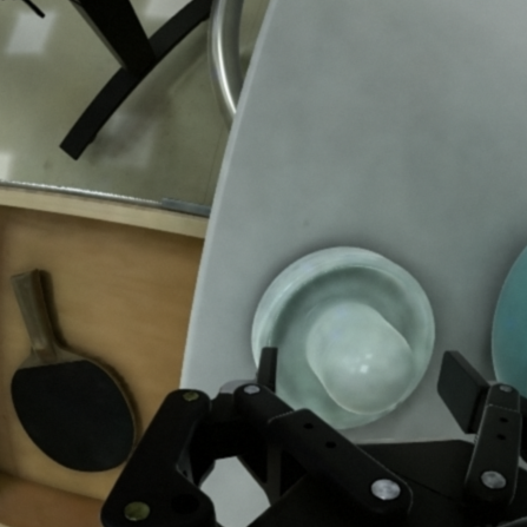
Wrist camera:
Which way should the end effector shift to line up with the black paddle located at [67, 423], left or right?
(A) left (B) right
-> A
How far is it from the fingertips to the curved metal tube located at [223, 40]?
(A) 0.053 m (B) 0.510 m (C) 0.113 m (D) 0.240 m
-> D
Tell me which way, left or right, the TCP should go for the surface at [331, 222].
(A) right (B) left
-> B
Does the hand's line of travel pass the surface at [268, 331] at a distance of 0.02 m or less?
(A) Yes (B) No
-> B
I need to know whether the surface at [139, 309] is less than 0.6 m from the hand's fingertips.
(A) Yes (B) No
-> A
